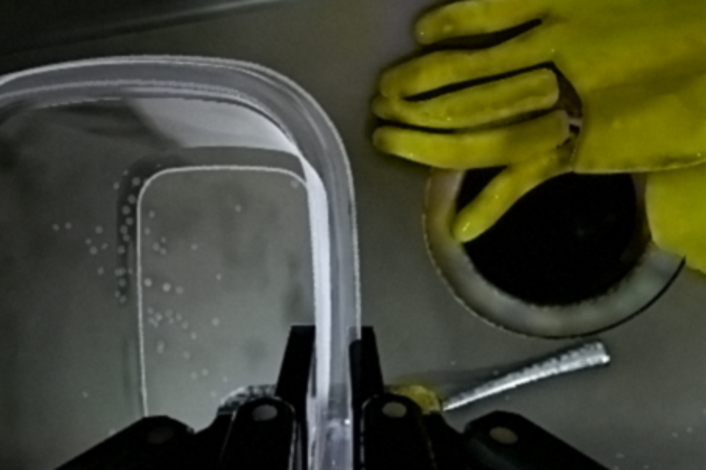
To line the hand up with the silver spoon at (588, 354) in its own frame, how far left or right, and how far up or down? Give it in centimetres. right: 11.9 cm; down: 5.3 cm
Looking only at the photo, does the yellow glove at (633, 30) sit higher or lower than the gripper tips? higher
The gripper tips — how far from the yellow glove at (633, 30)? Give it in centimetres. 18.6 cm
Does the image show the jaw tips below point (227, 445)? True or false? false
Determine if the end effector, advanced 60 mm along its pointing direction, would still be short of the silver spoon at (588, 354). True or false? true
